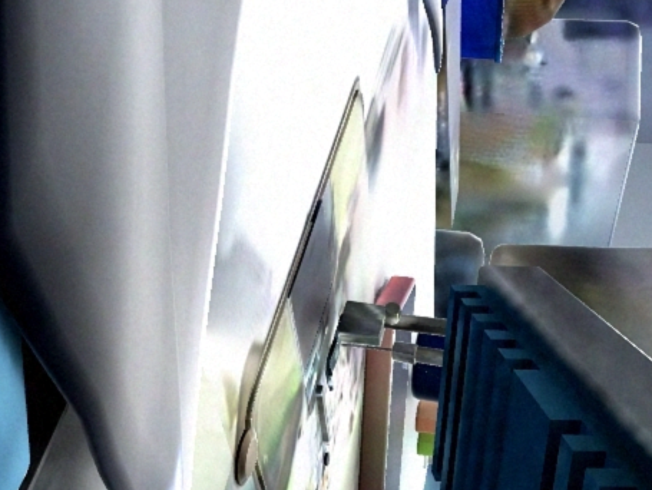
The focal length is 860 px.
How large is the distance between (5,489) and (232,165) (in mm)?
156

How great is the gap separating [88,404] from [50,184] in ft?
0.09

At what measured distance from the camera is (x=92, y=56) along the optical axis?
0.264ft

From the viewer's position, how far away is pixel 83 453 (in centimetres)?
15.7

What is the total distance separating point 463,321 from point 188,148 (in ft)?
0.25

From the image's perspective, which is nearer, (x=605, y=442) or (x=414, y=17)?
(x=605, y=442)

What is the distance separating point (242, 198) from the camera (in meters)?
0.24

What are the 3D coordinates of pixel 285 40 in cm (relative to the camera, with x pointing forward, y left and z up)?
(26.0, 1.2, 6.1)

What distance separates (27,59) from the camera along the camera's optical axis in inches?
2.45

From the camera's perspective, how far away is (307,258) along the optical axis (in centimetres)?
31.0

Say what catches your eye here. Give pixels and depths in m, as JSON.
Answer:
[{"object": "fabric pouch", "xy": [75, 78], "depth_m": 0.076}, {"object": "phone", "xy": [380, 456], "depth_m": 0.469}, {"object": "sewing machine slide plate", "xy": [317, 284], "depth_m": 0.330}]

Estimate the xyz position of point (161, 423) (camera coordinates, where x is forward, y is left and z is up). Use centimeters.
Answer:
(12.8, 2.5, -2.7)

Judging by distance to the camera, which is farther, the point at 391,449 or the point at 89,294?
the point at 391,449

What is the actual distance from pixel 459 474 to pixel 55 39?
0.05 metres

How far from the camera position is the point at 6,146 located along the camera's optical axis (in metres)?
0.06

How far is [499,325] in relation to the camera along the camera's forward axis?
7.3cm

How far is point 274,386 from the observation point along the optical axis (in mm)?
285

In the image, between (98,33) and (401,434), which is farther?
(401,434)
